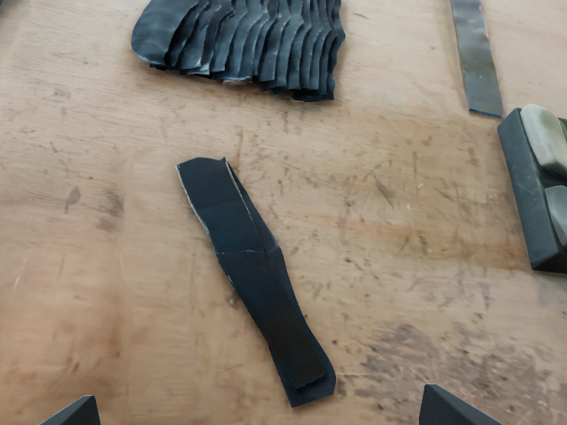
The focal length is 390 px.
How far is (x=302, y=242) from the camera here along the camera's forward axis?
1.033ft

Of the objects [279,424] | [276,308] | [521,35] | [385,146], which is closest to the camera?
[279,424]

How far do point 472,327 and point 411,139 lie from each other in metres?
0.193

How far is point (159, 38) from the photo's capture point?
389 millimetres

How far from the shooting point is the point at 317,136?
15.05 inches

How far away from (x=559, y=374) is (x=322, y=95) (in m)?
0.312

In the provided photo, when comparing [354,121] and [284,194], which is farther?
[354,121]

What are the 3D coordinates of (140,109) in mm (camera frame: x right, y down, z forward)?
(-129, -93, 358)

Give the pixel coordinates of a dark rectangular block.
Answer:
(541, 244)

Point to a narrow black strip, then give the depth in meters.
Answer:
[271,319], 0.270 meters

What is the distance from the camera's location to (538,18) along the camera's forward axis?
1.961 feet

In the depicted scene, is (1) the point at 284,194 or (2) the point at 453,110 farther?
(2) the point at 453,110

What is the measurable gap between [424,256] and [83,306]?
265mm

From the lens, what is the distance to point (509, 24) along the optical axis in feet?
1.871

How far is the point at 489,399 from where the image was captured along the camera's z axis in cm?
27.5

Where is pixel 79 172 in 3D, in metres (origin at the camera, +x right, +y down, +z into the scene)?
(-0.163, -0.032, 0.310)

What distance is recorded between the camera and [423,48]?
0.498 meters

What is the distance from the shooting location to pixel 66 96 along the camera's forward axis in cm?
34.9

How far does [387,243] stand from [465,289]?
72 mm
